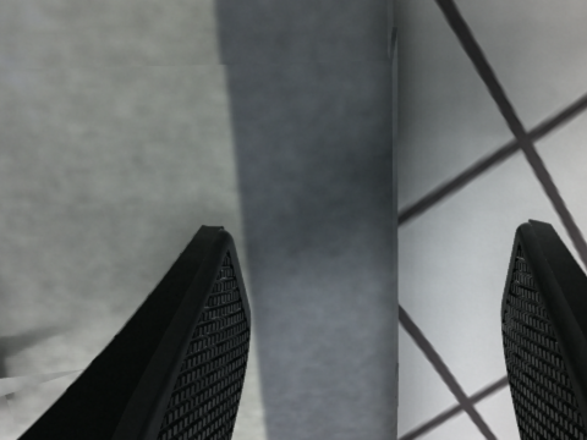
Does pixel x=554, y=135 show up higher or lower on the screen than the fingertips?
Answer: Pixel x=554, y=135 is higher in the picture.
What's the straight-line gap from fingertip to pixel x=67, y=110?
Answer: The gap is 5.4 cm.
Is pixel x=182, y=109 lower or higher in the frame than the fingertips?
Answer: Pixel x=182, y=109 is higher in the frame.
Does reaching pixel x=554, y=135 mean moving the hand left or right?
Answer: Easy: right.
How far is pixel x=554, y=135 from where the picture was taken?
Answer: The camera is 12.2 cm from pixel x=554, y=135.
